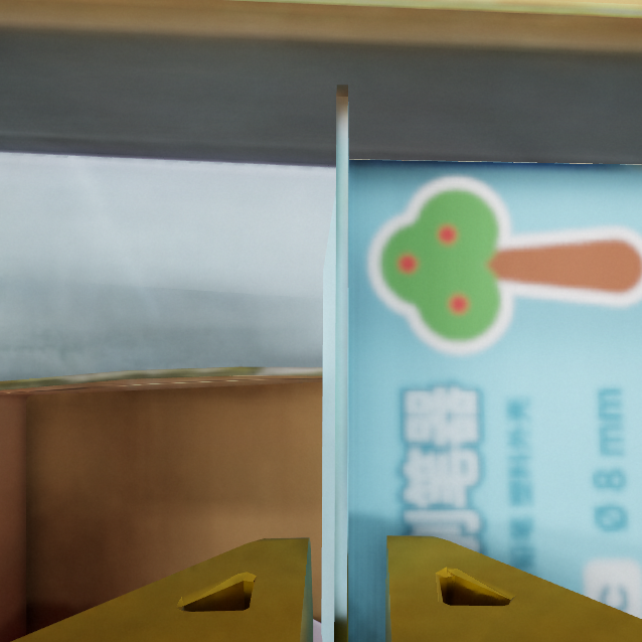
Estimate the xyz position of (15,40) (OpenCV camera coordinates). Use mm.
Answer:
(-62, -57, 198)

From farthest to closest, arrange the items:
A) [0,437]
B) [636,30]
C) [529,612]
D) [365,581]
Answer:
[0,437], [636,30], [365,581], [529,612]

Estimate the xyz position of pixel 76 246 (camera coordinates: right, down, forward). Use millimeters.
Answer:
(-70, -22, 283)

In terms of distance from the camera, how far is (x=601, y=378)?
0.095 metres

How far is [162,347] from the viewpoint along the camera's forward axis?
0.279m

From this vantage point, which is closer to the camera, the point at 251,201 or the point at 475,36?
the point at 475,36

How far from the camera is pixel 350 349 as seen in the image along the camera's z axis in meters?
0.095

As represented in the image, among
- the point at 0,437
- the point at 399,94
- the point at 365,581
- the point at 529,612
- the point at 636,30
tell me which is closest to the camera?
the point at 529,612

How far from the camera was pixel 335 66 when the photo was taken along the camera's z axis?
203 millimetres

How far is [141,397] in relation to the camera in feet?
0.896

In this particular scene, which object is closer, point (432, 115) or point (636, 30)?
point (636, 30)

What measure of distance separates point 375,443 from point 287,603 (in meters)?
0.028

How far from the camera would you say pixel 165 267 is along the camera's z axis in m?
0.282

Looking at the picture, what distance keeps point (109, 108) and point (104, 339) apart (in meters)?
0.071

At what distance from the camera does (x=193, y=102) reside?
23.1cm

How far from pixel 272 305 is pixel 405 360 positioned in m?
0.187

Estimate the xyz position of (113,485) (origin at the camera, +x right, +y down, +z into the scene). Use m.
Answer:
(-0.057, 0.045, 0.271)

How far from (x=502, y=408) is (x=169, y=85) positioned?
149mm

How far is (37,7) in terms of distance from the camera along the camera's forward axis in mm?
181

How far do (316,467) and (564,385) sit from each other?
0.181 meters

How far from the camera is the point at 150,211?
284 millimetres

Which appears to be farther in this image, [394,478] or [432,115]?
[432,115]

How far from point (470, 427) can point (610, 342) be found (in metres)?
0.016
